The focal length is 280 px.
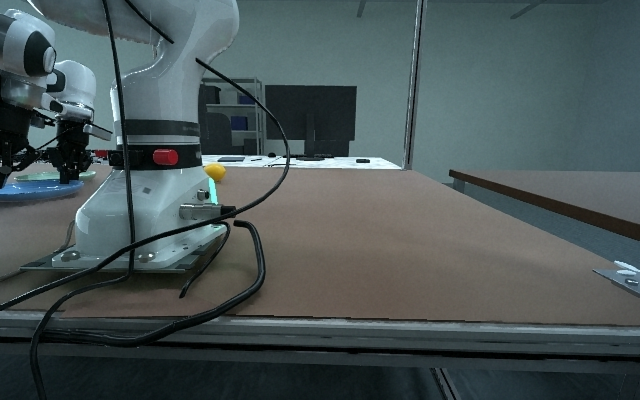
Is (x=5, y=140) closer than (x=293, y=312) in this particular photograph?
No

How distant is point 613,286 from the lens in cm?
33.7

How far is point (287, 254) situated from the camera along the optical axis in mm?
412

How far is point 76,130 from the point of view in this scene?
828 mm

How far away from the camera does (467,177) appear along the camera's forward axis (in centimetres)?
126.3

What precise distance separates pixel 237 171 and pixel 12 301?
1.03m

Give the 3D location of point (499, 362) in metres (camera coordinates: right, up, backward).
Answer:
(0.191, -0.173, -0.297)

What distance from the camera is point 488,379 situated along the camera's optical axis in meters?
1.10

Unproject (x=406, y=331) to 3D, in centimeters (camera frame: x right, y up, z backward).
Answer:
(8.2, -12.5, -26.6)

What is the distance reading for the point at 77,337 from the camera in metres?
0.26

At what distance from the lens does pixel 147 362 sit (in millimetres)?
1158

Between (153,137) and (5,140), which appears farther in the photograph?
(5,140)

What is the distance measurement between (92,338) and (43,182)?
84.1 centimetres

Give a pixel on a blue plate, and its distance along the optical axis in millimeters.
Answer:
(19, 194), 656 millimeters

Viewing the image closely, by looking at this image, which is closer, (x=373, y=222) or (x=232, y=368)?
(x=373, y=222)

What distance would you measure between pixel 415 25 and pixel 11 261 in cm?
148.7

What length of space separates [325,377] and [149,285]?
1.00 m

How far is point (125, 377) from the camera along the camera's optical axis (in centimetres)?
108.6
